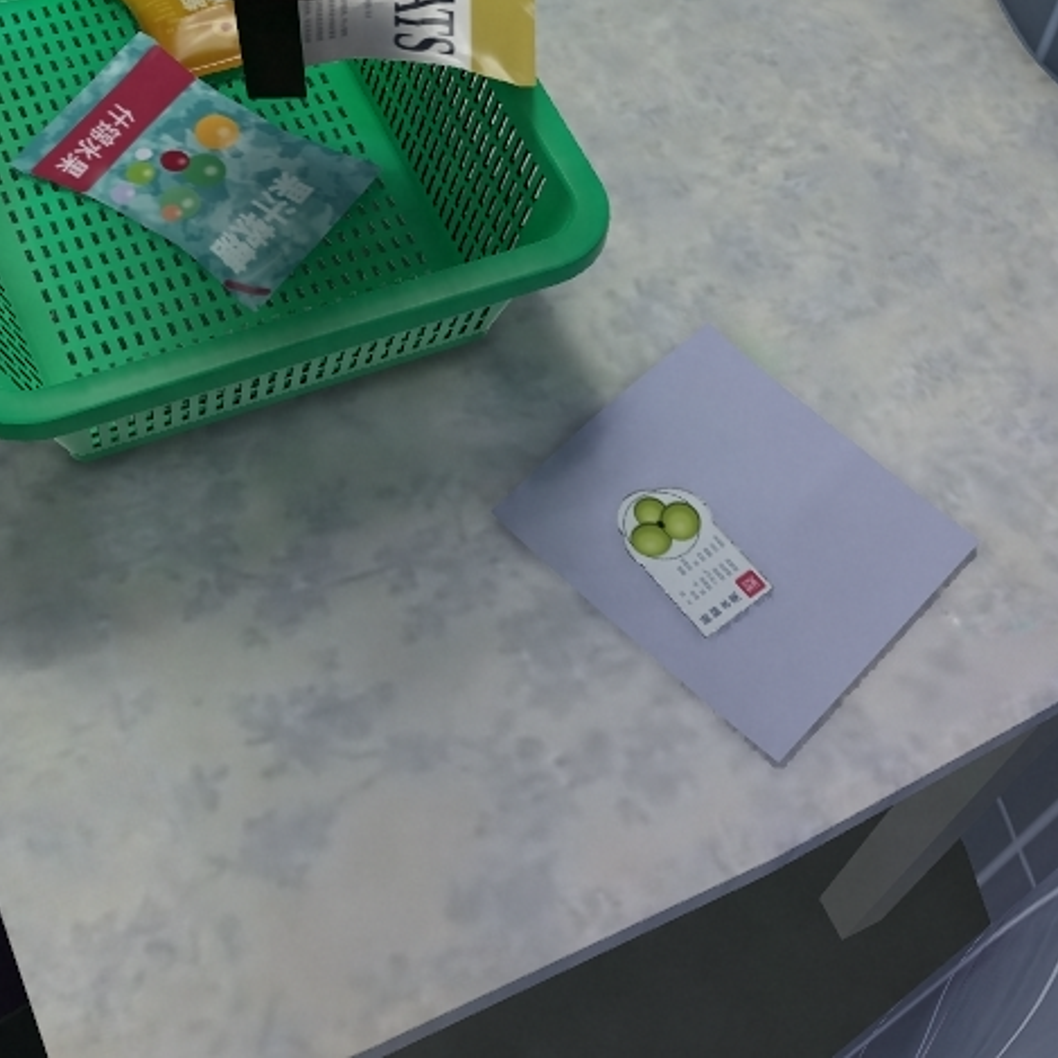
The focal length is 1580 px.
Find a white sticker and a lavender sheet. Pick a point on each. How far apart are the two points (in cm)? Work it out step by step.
White sticker: pixel (666, 556), depth ≈ 66.6 cm
Lavender sheet: pixel (878, 544), depth ≈ 68.6 cm
Difference across the image ≈ 9.2 cm
Depth difference = 68.6 − 66.6 = 2.0 cm
Total distance = √(difference across the image² + depth difference²) = √(9.2² + 2.0²) = 9.4 cm
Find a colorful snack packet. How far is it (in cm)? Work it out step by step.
Location: (242, 219)
Opposite edges: (77, 94), (320, 240)
Apparent size = √((320 − 77)² + (240 − 94)²) = 283 px
Actual size ≈ 13.6 cm
Distance = focal length × actual size ÷ apparent size = 1580 × 13.6 ÷ 283 = 75.9 cm
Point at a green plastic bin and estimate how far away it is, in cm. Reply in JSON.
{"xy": [574, 208], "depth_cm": 62.7}
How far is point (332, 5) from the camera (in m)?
0.620
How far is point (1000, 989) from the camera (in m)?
0.643
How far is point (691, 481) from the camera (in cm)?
68.8
